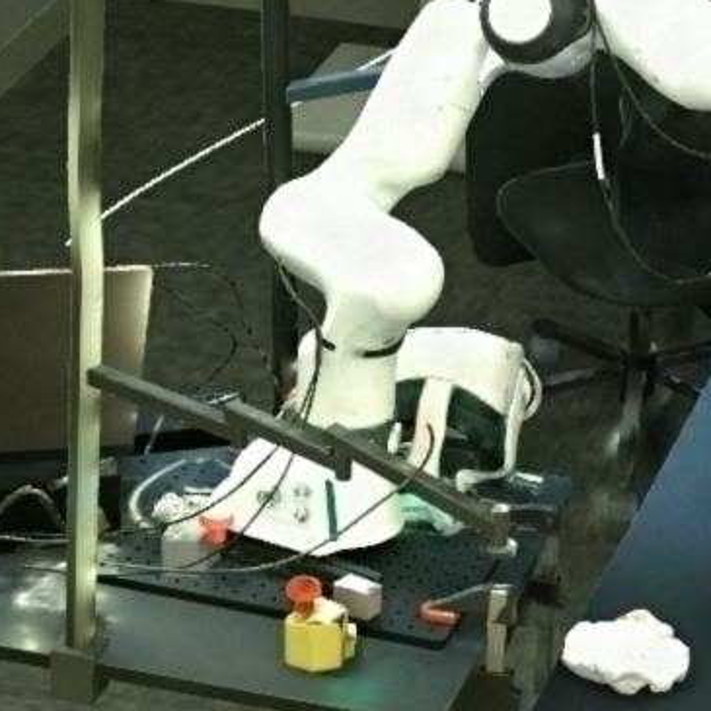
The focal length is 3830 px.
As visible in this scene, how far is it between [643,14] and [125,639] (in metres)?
0.893

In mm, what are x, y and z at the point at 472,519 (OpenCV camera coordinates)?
(114, 160, 3751)

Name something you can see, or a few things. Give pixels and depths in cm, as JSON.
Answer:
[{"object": "yellow block", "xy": [324, 637], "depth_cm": 416.4}, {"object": "crumpled white cloth", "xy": [620, 645], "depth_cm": 433.1}]

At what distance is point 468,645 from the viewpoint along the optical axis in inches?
167.17

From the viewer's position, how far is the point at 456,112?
13.696 feet

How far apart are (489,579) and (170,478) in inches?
16.86

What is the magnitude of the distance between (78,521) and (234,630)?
0.250 meters

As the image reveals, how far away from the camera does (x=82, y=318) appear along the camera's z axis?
13.183ft

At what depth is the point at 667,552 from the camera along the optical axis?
15.344 feet

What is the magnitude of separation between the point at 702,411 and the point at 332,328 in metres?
0.966

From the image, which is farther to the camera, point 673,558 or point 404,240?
point 673,558

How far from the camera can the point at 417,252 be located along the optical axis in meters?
4.133

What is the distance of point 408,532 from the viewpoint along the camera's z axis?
4431 millimetres

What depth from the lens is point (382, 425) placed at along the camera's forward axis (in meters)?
4.277

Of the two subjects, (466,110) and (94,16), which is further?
(466,110)

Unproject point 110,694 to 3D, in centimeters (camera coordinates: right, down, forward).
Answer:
(-37.0, 51.1, 577.9)

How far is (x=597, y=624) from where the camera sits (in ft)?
14.461

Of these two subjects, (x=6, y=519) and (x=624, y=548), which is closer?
(x=6, y=519)
